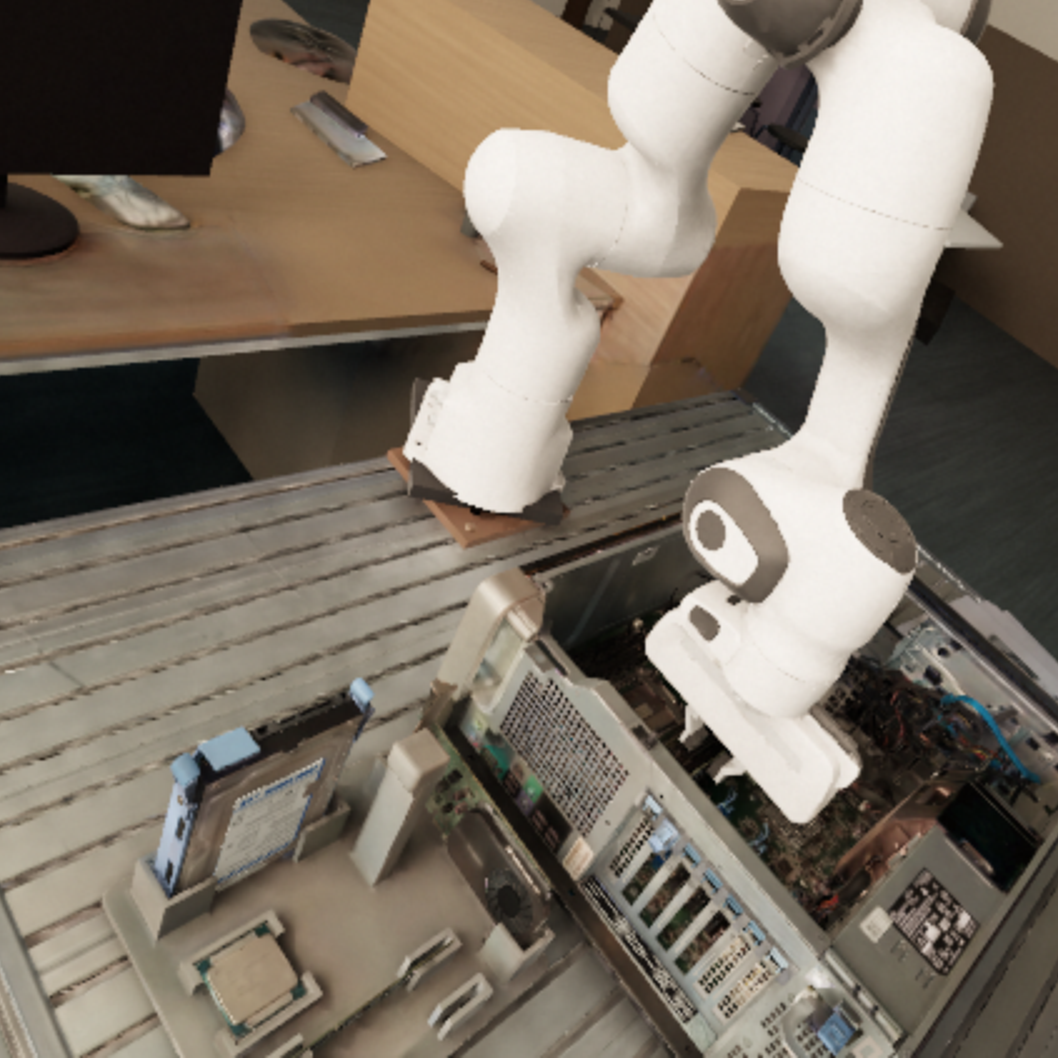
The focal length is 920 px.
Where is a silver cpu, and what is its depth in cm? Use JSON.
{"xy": [263, 984], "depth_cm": 56.2}
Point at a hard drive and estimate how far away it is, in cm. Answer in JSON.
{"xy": [241, 774], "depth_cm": 52.2}
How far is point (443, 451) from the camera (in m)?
0.983
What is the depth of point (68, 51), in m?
1.088
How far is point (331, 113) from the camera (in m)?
1.895
